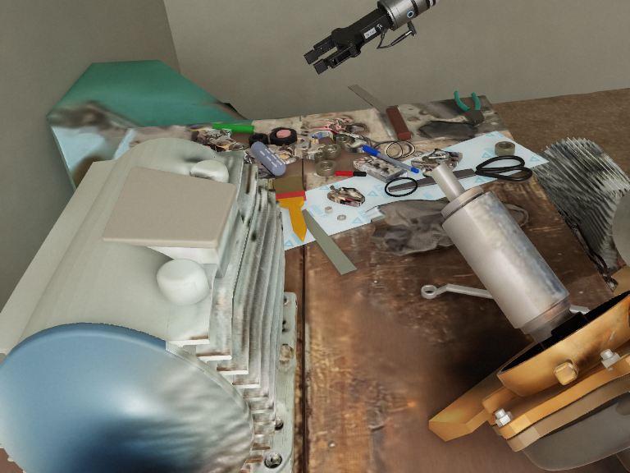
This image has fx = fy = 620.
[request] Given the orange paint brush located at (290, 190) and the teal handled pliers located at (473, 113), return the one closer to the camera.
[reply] orange paint brush
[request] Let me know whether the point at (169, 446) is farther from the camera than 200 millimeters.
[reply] Yes
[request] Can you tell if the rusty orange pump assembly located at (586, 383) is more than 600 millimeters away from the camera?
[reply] No
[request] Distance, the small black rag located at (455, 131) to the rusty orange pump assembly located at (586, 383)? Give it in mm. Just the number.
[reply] 756
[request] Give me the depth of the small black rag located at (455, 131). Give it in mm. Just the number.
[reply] 1148
